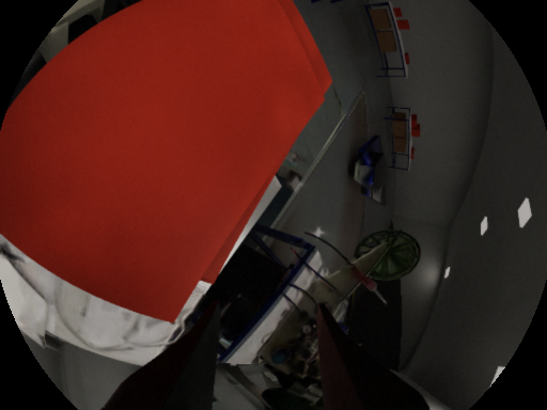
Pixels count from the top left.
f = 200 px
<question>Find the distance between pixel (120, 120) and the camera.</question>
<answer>9.6 cm.</answer>
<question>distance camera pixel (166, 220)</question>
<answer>14.1 cm.</answer>
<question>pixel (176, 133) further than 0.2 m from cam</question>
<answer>No.</answer>
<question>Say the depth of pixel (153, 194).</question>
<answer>12.9 cm.</answer>
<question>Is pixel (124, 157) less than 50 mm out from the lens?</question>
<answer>No.</answer>
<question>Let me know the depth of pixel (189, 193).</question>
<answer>15.4 cm.</answer>
